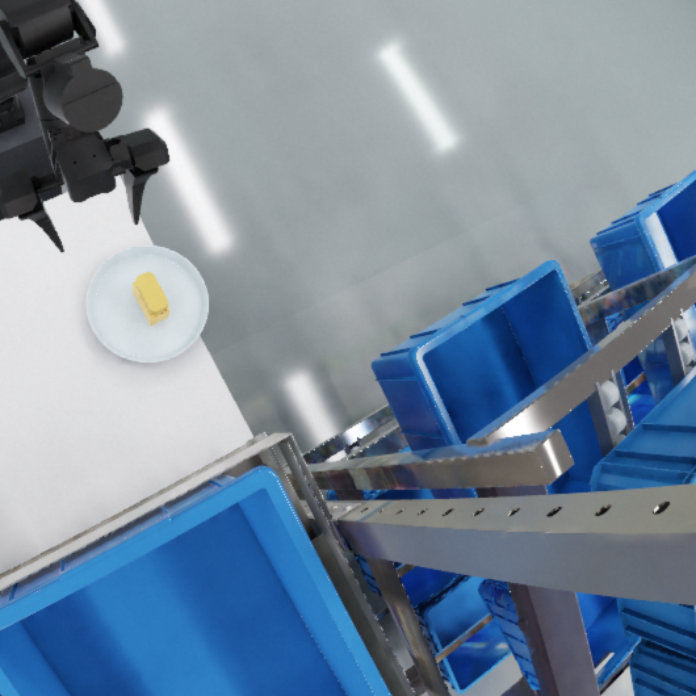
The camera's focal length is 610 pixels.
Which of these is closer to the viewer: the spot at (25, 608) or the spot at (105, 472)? The spot at (25, 608).
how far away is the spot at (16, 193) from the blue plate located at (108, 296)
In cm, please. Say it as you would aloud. Thirty-four centimetres.
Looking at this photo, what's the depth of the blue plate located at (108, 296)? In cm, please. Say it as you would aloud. Eighty-six centimetres.
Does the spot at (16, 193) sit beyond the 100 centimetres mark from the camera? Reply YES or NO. NO.
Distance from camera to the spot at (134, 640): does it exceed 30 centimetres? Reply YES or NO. YES.
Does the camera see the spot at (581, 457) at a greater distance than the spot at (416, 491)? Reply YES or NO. NO.
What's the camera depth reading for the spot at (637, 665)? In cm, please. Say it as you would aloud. Seventy-three centimetres.
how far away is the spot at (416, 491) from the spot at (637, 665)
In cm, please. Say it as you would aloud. Eighty-four centimetres.
